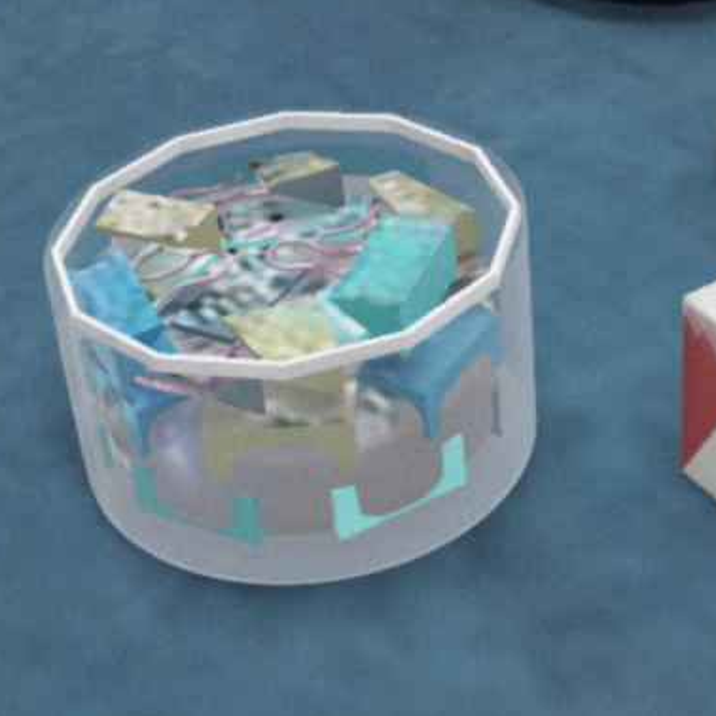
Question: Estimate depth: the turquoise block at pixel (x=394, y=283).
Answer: around 43.4 centimeters

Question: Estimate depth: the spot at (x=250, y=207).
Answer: around 50.0 centimeters

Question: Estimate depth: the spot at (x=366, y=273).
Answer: around 43.8 centimeters

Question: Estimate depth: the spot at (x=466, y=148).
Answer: around 46.9 centimeters

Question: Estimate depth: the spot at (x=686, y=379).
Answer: around 44.5 centimeters

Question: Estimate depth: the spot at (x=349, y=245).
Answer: around 48.7 centimeters

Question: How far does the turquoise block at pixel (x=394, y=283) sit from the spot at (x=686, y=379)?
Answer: around 6.2 centimeters

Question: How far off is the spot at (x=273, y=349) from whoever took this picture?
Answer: around 42.9 centimeters

